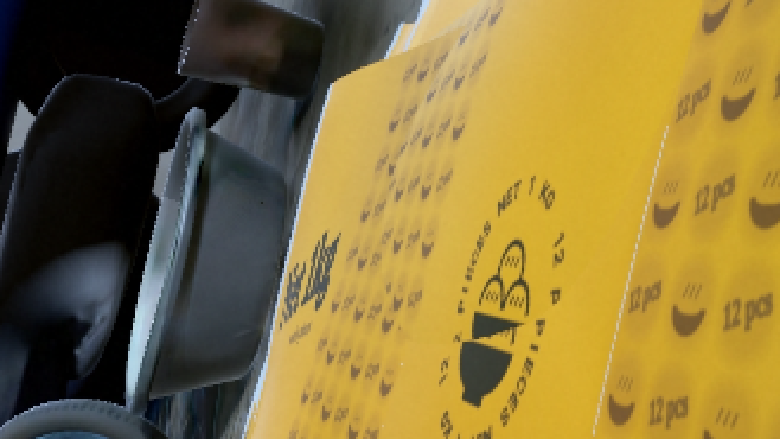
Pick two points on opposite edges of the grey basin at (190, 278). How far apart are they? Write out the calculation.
Actual size: about 30.9 cm
Edges: (183, 391), (240, 147)
Size in pixels = sqrt((240 - 183)^2 + (391 - 147)^2) = 251 px
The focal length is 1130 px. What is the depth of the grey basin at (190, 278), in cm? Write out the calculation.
Depth = focal length * actual size / size in pixels = 1130 * 30.9 / 251 = 139.1 cm
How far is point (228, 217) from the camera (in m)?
1.328
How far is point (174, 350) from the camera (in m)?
1.329
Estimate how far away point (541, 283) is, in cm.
40.7
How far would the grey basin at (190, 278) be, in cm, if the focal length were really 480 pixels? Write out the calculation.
Depth = focal length * actual size / size in pixels = 480 * 30.9 / 251 = 59.1 cm
